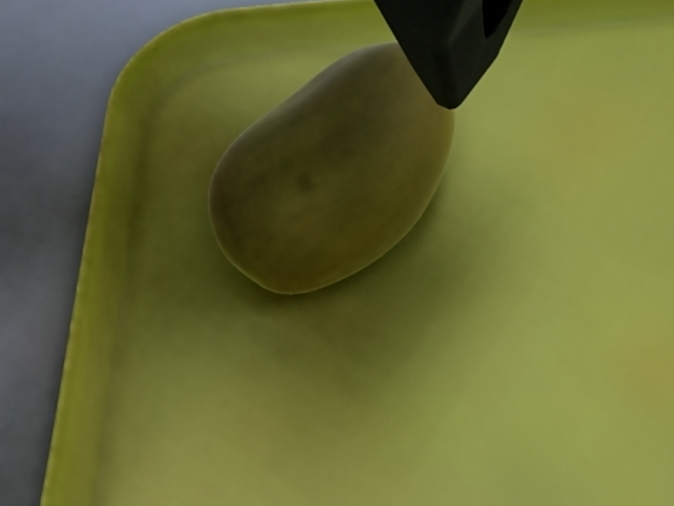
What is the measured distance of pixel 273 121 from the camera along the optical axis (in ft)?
0.61

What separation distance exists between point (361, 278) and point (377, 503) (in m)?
0.06

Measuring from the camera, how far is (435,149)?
0.643ft

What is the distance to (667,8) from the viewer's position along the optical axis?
0.25 m

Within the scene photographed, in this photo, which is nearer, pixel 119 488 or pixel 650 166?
pixel 119 488

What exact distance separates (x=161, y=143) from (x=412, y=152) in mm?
88

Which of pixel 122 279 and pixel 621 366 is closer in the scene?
pixel 621 366

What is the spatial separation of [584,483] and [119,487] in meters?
0.10

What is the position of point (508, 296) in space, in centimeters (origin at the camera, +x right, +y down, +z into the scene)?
(4.1, 1.0, 20.9)

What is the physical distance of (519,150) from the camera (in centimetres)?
23.0

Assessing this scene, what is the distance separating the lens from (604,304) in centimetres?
20.5

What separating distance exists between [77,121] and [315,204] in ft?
0.36

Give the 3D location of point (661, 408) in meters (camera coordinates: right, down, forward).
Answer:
(0.070, 0.034, 0.191)

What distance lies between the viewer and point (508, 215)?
220 mm

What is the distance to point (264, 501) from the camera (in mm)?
191

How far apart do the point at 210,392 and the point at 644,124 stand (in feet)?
0.43

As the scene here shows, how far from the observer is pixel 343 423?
19.8 centimetres

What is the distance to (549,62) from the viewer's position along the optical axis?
0.24m

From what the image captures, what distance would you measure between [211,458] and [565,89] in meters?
0.13

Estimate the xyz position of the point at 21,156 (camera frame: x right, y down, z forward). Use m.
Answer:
(-0.093, -0.028, 0.254)

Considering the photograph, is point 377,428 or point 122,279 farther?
point 122,279
